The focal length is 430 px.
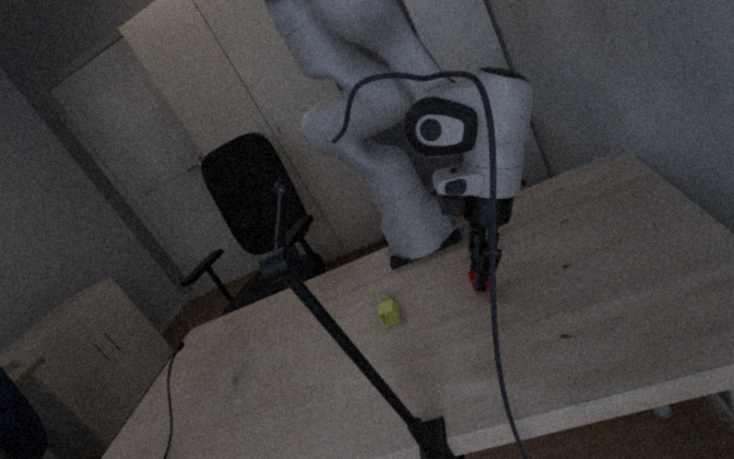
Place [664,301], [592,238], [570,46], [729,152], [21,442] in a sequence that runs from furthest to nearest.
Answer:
[21,442], [570,46], [592,238], [729,152], [664,301]

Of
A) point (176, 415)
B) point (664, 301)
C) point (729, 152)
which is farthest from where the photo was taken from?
point (176, 415)

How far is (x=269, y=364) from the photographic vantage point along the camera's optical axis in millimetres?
904

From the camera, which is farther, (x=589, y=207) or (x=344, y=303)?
(x=344, y=303)

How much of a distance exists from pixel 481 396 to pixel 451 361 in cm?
8.7

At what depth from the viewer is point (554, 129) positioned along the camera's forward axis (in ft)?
5.34

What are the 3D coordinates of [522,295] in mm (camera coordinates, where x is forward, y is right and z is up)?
(710, 251, -107)

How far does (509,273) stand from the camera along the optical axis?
776mm

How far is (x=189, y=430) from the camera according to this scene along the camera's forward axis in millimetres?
838

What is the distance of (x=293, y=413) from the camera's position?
0.73 metres

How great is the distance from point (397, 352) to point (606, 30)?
2.303ft

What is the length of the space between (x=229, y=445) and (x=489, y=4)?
5.984ft

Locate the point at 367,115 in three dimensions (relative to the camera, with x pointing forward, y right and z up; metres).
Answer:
(0.850, 0.000, 0.222)

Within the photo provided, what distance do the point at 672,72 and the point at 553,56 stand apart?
2.048 feet

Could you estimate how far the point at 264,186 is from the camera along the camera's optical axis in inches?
79.43

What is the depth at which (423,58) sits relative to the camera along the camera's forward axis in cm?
71.4

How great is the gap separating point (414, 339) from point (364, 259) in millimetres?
400

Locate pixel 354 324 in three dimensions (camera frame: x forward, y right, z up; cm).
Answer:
(87.9, -2.6, -19.2)

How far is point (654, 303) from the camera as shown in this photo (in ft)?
1.89

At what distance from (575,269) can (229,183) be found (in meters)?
1.73

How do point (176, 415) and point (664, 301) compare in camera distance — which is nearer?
point (664, 301)

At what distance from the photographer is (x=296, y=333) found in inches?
37.78

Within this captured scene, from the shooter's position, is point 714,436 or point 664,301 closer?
point 664,301
